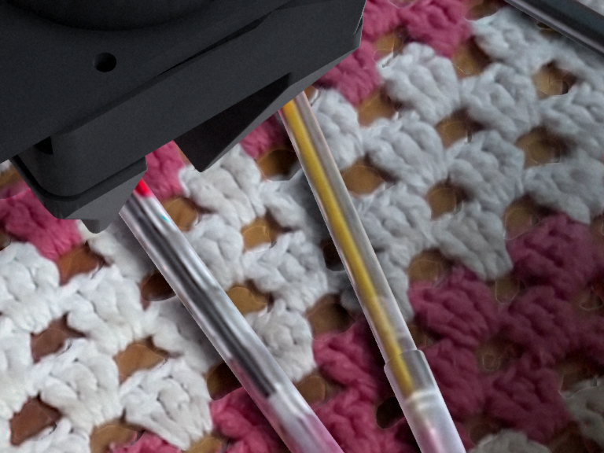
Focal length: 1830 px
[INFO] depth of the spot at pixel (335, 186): 42.8 cm.
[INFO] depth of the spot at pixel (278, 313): 42.4 cm.
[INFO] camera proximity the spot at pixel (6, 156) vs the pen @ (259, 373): The spot at pixel (6, 156).
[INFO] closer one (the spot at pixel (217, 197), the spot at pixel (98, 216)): The spot at pixel (98, 216).
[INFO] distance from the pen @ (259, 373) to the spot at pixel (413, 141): 7.8 cm.
